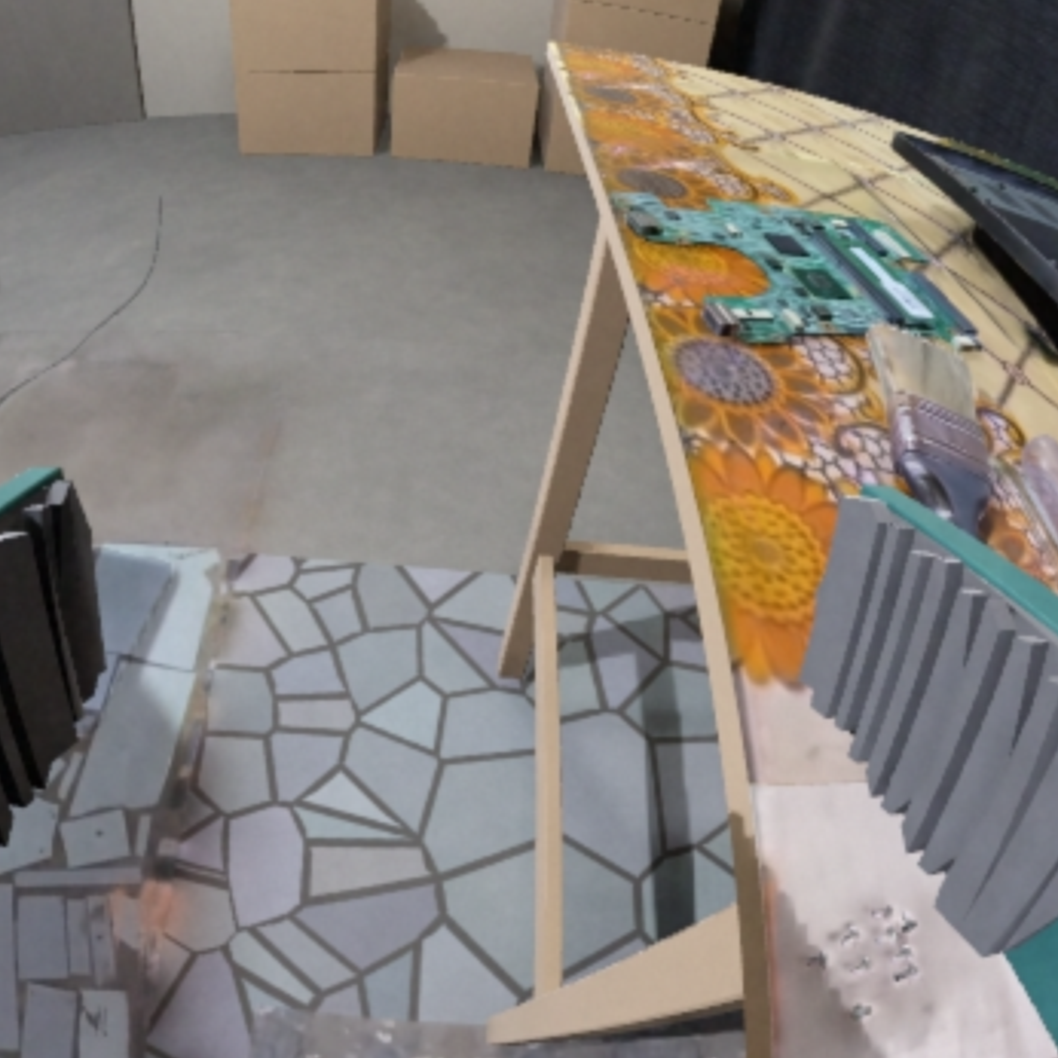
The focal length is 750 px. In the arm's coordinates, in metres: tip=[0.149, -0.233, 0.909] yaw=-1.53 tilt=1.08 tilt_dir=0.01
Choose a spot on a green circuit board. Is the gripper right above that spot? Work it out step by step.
Green circuit board: at (830, 264)
Spot straight below the gripper: (389, 1022)
Gap right in the picture ≈ 0.181 m
Gap up in the picture ≈ 0.246 m
Picture right, in the arm's axes = (cos(yaw), sin(yaw)) = (cos(-1.53), sin(-1.53)) = (0.041, -0.999)
Picture up, in the arm's axes = (-sin(yaw), cos(yaw)) = (0.999, 0.041)
Move = gap right · picture right + gap up · picture up = 0.181 · (0.041, -0.999) + 0.246 · (0.999, 0.041) = (0.253, -0.171) m
Goal = tip + move = (0.149, -0.233) + (0.253, -0.171) = (0.402, -0.404) m
Length of the move = √(0.253² + (-0.171)²) = 0.305 m
Lined up (within 0.02 m)? 0.305 ≥ 0.02, so no
